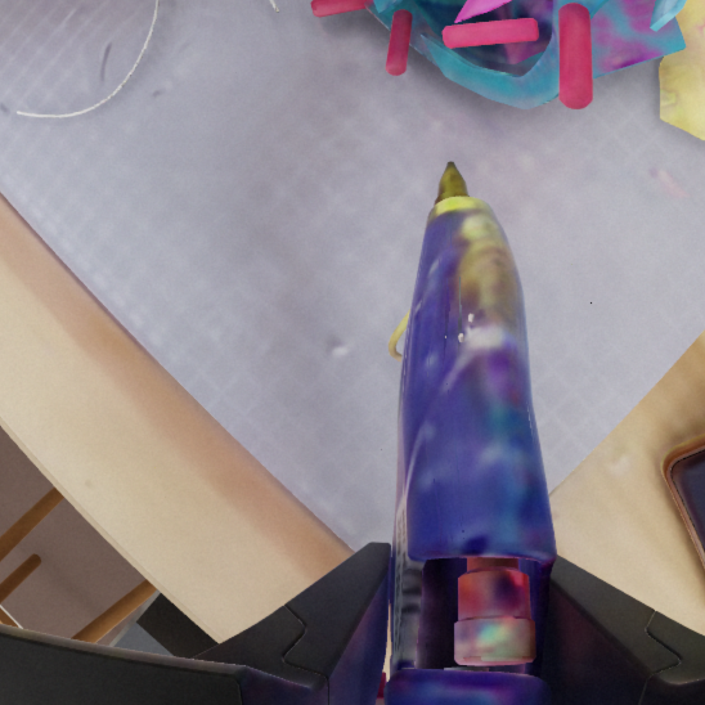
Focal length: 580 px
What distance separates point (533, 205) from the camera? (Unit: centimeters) 17.4 centimeters
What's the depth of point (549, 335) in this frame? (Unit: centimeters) 17.6 centimeters
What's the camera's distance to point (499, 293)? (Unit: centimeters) 9.4 centimeters
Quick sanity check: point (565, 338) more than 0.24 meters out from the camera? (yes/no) no
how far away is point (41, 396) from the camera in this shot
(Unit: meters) 0.199 meters
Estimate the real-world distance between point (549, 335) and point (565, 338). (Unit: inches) 0.2 inches
